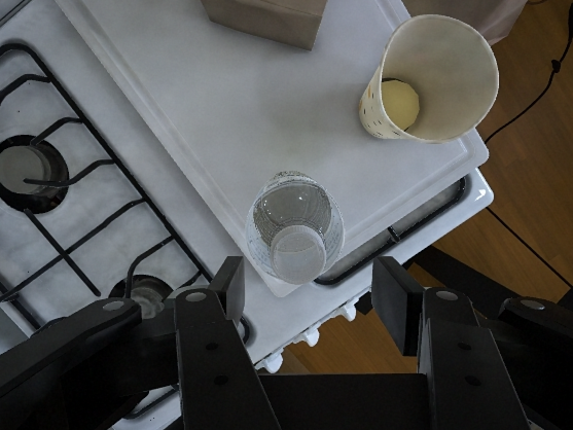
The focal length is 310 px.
Does the water bottle at <306, 210> lie farther from the camera than the coffee cup at <459, 74>? (Y/N)
N
Does pixel <481, 248> lie farther from the camera than the burner grate at <54, 127>? (Y/N)
Y
Does the knob at <312, 338> lie farther from the camera than pixel <319, 86>? (Y/N)
Y
Does pixel <133, 309> lie farther from the camera than pixel <178, 111>? (Y/N)
N
In this picture, how far from the camera is pixel <503, 143>?
129.2 cm
What distance is pixel <367, 328> from the camera at?
143.2 cm
